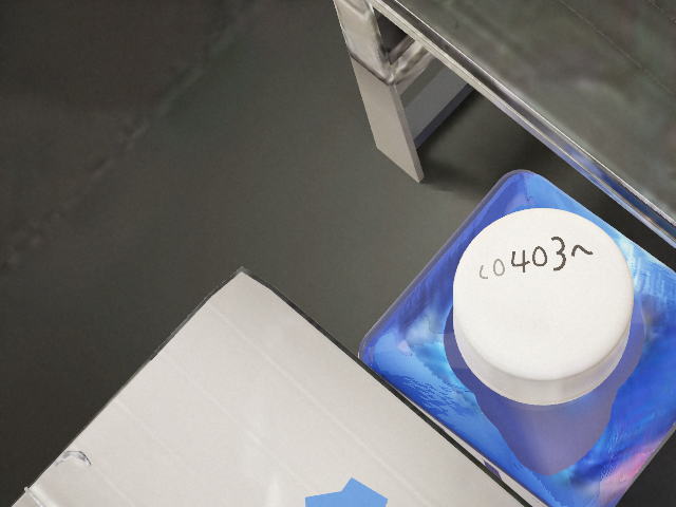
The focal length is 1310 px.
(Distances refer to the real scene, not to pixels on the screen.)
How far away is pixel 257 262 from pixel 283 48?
0.287 ft

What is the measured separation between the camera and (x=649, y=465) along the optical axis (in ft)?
1.480

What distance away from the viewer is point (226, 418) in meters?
0.316

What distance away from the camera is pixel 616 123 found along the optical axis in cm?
32.7

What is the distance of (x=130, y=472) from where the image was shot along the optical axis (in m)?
0.315

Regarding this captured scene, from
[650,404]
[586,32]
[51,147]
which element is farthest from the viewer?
[51,147]

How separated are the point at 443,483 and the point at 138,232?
8.99 inches

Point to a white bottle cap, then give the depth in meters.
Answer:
(536,278), 0.283 meters

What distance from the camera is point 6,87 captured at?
52.6cm

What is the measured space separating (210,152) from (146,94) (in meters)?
0.037

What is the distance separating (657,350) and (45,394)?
25.6 cm

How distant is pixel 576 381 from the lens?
0.930 feet

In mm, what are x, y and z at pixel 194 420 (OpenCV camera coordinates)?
(-35, 40, 317)

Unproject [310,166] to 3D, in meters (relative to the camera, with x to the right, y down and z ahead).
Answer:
(-0.011, -0.033, 0.499)

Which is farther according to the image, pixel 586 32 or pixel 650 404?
pixel 586 32

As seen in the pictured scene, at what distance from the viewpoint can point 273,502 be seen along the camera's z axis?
1.013 ft

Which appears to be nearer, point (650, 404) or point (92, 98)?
point (650, 404)

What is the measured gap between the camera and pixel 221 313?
32.4cm
